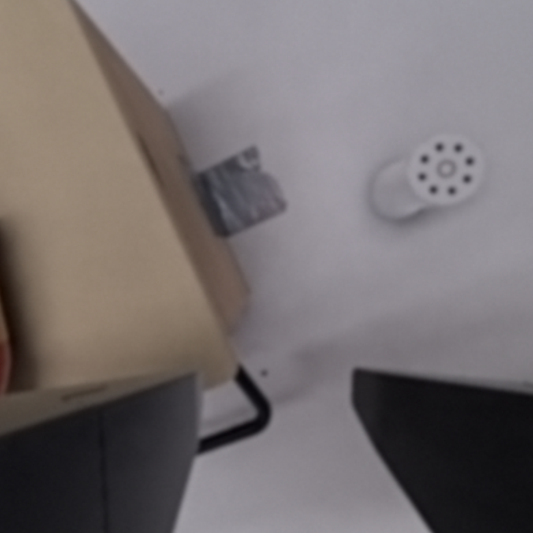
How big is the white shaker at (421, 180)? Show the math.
Physical span ≈ 5.7 cm
Edges: (373, 205), (482, 151)
Span in pixels = √((482 − 373)² + (205 − 151)²) = 122 px
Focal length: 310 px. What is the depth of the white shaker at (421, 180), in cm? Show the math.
Distance from the camera = focal length × physical span ÷ span in pixels = 310 × 5.7 ÷ 122 = 14.5 cm
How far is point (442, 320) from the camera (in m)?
0.184
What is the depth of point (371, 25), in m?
0.177
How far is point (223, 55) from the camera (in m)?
0.190
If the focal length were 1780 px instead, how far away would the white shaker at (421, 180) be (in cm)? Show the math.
Distance from the camera = focal length × physical span ÷ span in pixels = 1780 × 5.7 ÷ 122 = 83.2 cm
